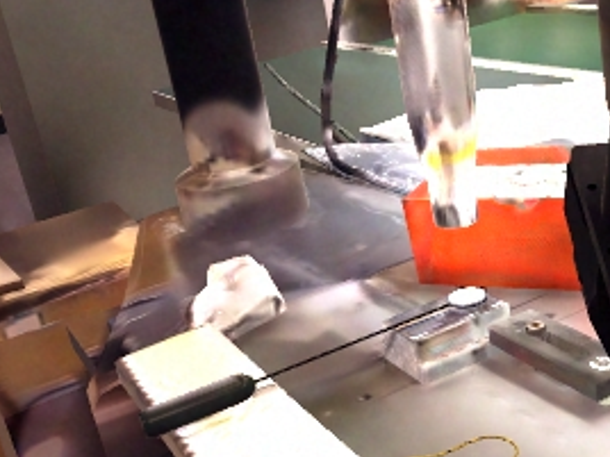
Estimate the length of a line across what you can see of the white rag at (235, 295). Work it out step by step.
Actual size ≈ 7.2 cm
Edge pixels: (184, 321), (270, 278)
Size in pixels = √((270 − 184)² + (321 − 278)²) = 96 px
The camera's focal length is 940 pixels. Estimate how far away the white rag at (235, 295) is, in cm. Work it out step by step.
Distance = focal length × actual size ÷ size in pixels = 940 × 7.2 ÷ 96 = 70.5 cm
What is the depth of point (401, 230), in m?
0.859
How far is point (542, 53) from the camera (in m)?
1.604
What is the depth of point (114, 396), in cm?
69.5
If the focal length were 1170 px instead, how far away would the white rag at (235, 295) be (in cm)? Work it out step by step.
Distance = focal length × actual size ÷ size in pixels = 1170 × 7.2 ÷ 96 = 87.8 cm
